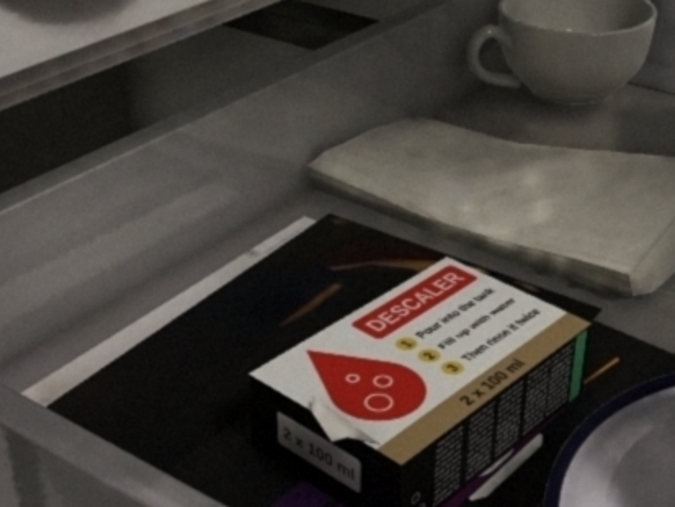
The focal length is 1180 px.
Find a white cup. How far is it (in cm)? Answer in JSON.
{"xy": [533, 30], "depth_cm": 70.2}
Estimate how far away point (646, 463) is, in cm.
38.5
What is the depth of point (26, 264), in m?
0.49
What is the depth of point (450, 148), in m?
0.66
